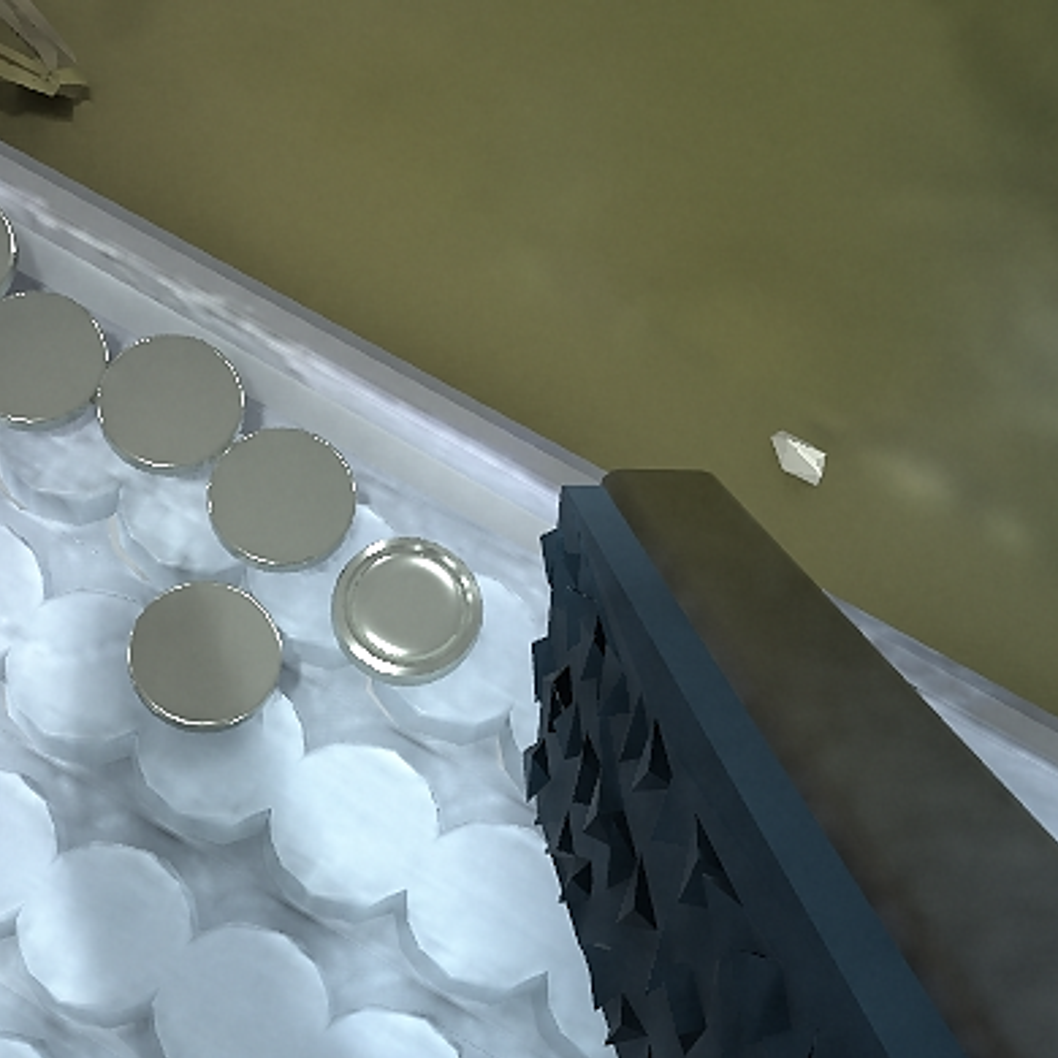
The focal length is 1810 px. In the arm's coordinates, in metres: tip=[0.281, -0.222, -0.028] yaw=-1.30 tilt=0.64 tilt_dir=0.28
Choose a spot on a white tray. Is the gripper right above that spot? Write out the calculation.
White tray: at (400, 454)
Going straight down, the gripper lands at: (257, 784)
Offset right in the image ≈ 0.011 m
Offset up in the image ≈ 0.027 m
Image right, in the arm's axes = (cos(yaw), sin(yaw)) = (cos(-1.30), sin(-1.30)) = (0.267, -0.964)
Image up, in the arm's axes = (-sin(yaw), cos(yaw)) = (0.964, 0.267)
Move = offset right * image right + offset up * image up = 0.011 * (0.267, -0.964) + 0.027 * (0.964, 0.267) = (0.029, -0.003) m
Target = tip + move = (0.281, -0.222) + (0.029, -0.003) = (0.310, -0.225) m
Length of the move = sqrt(0.029^2 + (-0.003)^2) = 0.029 m
Lined up (within 0.02 m)? 0.029 >= 0.02, so no
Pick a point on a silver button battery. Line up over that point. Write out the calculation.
Silver button battery: at (218, 668)
Going straight down, the gripper lands at: (257, 784)
Offset right in the image ≈ -0.003 m
Offset up in the image ≈ 0.008 m
Image right, in the arm's axes = (cos(yaw), sin(yaw)) = (cos(-1.30), sin(-1.30)) = (0.267, -0.964)
Image up, in the arm's axes = (-sin(yaw), cos(yaw)) = (0.964, 0.267)
Move = offset right * image right + offset up * image up = -0.003 * (0.267, -0.964) + 0.008 * (0.964, 0.267) = (0.007, 0.005) m
Target = tip + move = (0.281, -0.222) + (0.007, 0.005) = (0.288, -0.217) m
Length of the move = sqrt(0.007^2 + 0.005^2) = 0.009 m
Lined up before moving (within 0.02 m)? 0.009 < 0.02, so yes
